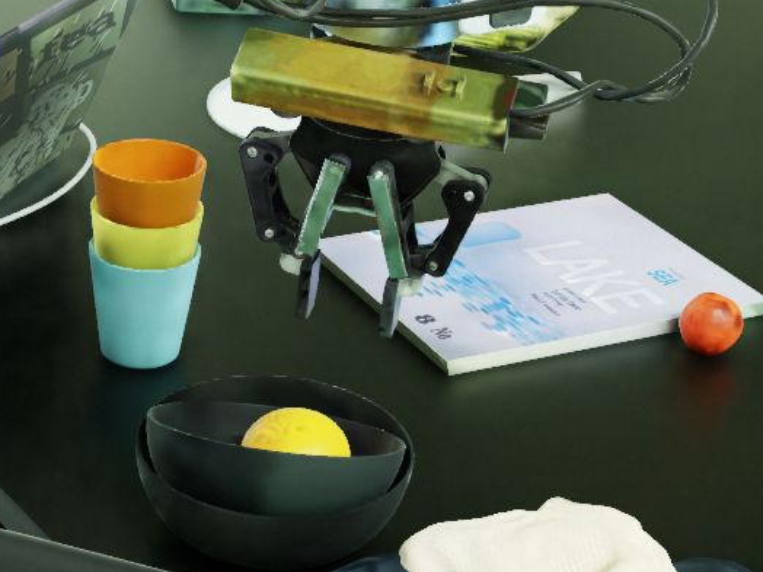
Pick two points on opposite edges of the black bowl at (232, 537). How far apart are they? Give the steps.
Physical span ≈ 17.0 cm
Opposite edges: (140, 473), (410, 473)
Apparent span = 410 - 140 = 270 px
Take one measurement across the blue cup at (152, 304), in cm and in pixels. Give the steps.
Physical span ≈ 6.5 cm
Opposite edges: (94, 302), (189, 306)
Apparent span = √((189 - 94)² + (306 - 302)²) = 95 px
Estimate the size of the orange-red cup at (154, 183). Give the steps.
Physical span ≈ 7.2 cm
Opposite edges: (94, 183), (202, 183)
Apparent span = 202 - 94 = 108 px
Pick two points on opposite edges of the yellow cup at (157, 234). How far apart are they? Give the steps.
Physical span ≈ 7.1 cm
Opposite edges: (93, 231), (197, 237)
Apparent span = √((197 - 93)² + (237 - 231)²) = 104 px
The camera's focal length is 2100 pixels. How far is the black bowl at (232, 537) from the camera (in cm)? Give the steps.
Depth = focal length × physical span / apparent span = 2100 × 17.0 / 270 = 132.2 cm
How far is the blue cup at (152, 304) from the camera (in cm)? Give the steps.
Depth = focal length × physical span / apparent span = 2100 × 6.5 / 95 = 143.7 cm
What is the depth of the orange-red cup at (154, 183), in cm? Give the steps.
Depth = focal length × physical span / apparent span = 2100 × 7.2 / 108 = 140.0 cm
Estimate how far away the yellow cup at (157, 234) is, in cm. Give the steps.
Depth = focal length × physical span / apparent span = 2100 × 7.1 / 104 = 143.4 cm
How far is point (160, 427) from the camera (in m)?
1.217
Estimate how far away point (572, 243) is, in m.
1.691
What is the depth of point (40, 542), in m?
0.516
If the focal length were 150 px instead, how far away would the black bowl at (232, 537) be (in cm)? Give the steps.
Depth = focal length × physical span / apparent span = 150 × 17.0 / 270 = 9.4 cm
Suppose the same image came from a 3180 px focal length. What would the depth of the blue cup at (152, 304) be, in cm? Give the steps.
Depth = focal length × physical span / apparent span = 3180 × 6.5 / 95 = 217.6 cm
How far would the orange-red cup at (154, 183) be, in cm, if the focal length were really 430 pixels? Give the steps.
Depth = focal length × physical span / apparent span = 430 × 7.2 / 108 = 28.7 cm
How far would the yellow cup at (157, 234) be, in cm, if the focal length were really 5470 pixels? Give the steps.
Depth = focal length × physical span / apparent span = 5470 × 7.1 / 104 = 373.4 cm
